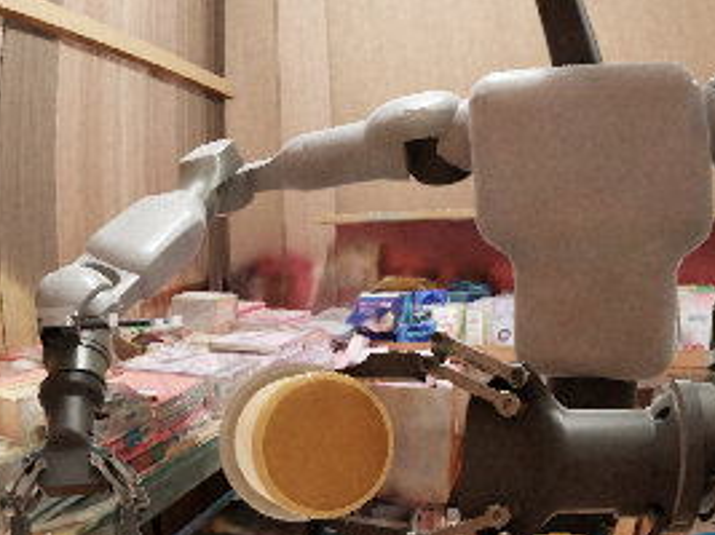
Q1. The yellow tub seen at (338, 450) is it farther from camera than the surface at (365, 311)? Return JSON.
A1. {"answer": false}

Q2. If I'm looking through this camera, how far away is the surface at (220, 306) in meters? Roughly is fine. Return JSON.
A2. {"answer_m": 1.6}

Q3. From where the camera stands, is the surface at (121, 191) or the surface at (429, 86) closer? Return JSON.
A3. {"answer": "surface at (121, 191)"}

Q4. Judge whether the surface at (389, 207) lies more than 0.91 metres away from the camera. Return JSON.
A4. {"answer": true}

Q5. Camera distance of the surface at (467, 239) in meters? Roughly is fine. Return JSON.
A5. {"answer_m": 1.9}

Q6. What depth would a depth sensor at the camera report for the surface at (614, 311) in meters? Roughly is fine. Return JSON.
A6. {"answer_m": 0.6}

